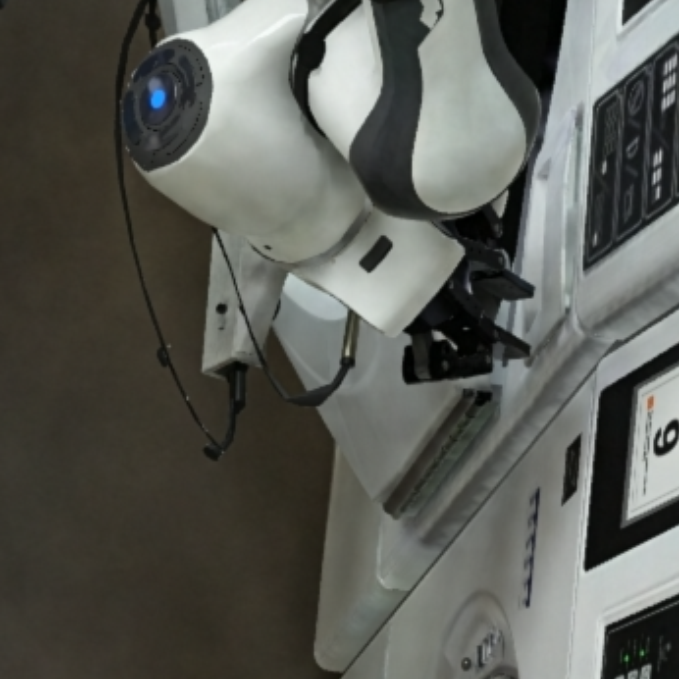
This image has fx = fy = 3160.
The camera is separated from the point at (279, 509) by 2.71 m.
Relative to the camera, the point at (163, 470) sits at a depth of 2.70 m.
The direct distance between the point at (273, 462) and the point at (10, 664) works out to 0.29 m.
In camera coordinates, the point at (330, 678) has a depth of 2.67 m.
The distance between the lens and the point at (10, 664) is 2.62 m.
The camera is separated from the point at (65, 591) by 2.65 m.
